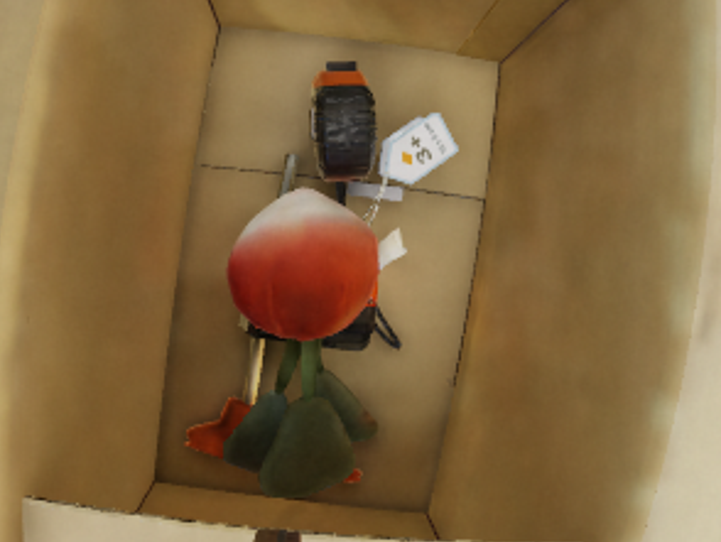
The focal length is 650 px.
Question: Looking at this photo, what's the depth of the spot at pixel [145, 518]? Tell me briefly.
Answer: 188 millimetres, roughly.

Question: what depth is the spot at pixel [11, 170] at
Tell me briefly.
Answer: Roughly 163 millimetres from the viewpoint.

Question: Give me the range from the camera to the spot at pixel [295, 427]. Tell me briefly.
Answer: 380 millimetres or so.

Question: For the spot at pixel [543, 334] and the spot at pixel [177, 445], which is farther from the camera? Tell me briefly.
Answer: Farther: the spot at pixel [177, 445]

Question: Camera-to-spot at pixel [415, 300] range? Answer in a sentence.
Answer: It's about 440 millimetres away.

